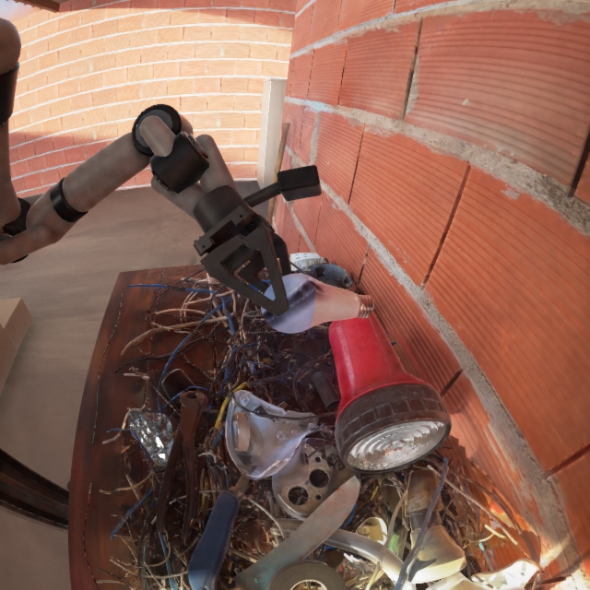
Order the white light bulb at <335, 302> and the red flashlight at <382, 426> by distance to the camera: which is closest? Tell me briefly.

That's the red flashlight.

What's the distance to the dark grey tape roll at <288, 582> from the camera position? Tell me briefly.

Close to 6.7 inches.

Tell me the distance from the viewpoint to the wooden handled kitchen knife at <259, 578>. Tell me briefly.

The depth is 7.1 inches.

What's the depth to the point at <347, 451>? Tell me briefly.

The camera is 9.7 inches from the point at <347, 451>.

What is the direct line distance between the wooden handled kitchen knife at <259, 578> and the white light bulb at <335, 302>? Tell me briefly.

Approximately 11.4 inches.

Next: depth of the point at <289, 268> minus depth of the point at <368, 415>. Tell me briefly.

Roughly 3.4 inches farther from the camera.

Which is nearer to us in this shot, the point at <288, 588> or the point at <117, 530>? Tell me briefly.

The point at <288, 588> is closer.

